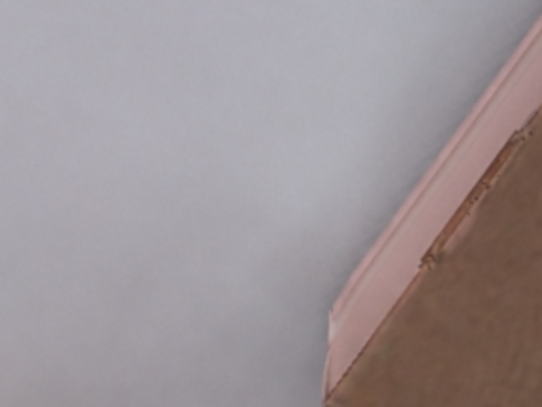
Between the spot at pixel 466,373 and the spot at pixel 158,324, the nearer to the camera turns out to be the spot at pixel 466,373.
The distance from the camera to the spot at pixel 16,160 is 15.8 in.
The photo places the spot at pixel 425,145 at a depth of 15.4 in.
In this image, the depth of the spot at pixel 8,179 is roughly 15.7 in.
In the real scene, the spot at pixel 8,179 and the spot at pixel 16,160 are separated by 0.4 in, point to point.
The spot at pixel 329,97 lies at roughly 15.5 in from the camera.
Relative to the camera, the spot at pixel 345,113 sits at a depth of 15.5 in.
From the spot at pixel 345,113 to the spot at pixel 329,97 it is 0.4 in.
